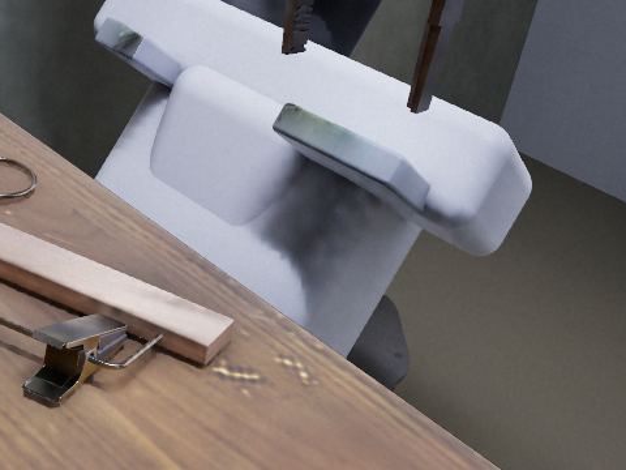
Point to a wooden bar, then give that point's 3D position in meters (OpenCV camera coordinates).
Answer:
[175,330], at (-0.063, 0.044, 0.355)

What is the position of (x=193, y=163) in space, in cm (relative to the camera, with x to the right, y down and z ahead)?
(-12.2, -7.3, 79.2)

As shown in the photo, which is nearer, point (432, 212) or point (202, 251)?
point (432, 212)

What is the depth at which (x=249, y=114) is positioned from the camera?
29.83 inches

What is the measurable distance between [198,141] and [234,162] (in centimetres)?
5.1

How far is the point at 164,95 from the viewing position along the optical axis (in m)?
0.843

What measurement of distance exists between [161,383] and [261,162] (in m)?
0.425

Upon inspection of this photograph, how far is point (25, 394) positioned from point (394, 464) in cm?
15.8

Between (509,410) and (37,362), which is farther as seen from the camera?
(509,410)

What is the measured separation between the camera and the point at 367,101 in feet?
2.354

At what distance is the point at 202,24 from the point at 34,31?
710 mm

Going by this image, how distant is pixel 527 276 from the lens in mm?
2252

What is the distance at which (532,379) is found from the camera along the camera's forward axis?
6.006ft

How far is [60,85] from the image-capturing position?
1497 mm

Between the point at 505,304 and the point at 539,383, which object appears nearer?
the point at 539,383

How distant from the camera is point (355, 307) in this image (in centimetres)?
82.2

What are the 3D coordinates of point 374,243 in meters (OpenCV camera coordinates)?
(0.064, 0.009, 0.786)

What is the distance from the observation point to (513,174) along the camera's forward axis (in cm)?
69.7
